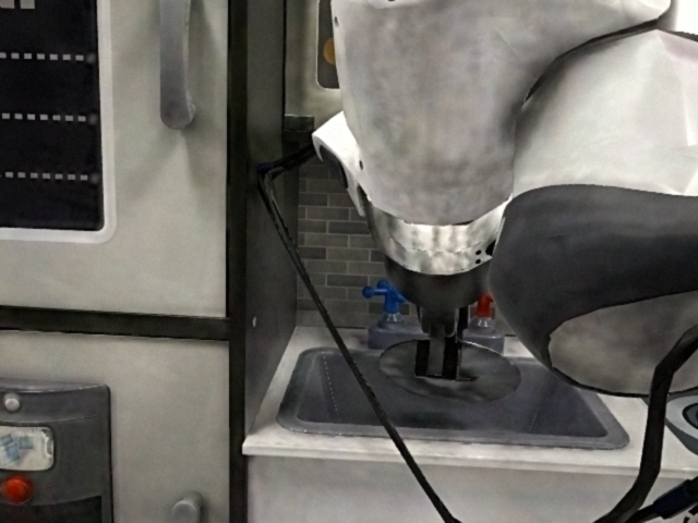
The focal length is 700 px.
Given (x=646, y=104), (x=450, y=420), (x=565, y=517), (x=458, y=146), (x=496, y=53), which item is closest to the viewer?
(x=646, y=104)

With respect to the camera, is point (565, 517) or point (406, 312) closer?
point (565, 517)

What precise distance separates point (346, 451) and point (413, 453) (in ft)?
0.15

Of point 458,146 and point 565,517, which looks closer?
point 458,146

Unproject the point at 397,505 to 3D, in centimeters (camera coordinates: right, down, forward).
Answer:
(3.4, 17.3, 49.7)

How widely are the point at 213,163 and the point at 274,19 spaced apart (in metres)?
0.15

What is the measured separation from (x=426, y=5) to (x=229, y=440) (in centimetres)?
34.7

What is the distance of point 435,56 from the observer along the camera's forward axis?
0.835 feet

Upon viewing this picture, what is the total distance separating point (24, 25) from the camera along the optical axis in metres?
0.44

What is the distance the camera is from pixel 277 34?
0.55m

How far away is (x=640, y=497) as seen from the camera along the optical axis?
229mm

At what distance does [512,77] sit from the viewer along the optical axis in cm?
27.4

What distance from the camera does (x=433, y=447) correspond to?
48.2cm

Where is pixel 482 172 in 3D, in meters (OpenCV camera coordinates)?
(0.061, -0.040, 0.317)

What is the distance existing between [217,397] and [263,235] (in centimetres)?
12.4

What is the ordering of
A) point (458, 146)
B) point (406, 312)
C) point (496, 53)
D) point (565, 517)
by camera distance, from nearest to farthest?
1. point (496, 53)
2. point (458, 146)
3. point (565, 517)
4. point (406, 312)

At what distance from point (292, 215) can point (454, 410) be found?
243 millimetres

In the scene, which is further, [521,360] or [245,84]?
[521,360]

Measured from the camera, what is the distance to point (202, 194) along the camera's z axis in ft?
1.50

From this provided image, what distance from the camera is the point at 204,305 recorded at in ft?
1.55

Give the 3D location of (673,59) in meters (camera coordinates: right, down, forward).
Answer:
(0.113, -0.071, 0.244)

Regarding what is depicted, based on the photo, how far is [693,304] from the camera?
0.21m

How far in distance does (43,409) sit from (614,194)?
40.2 cm
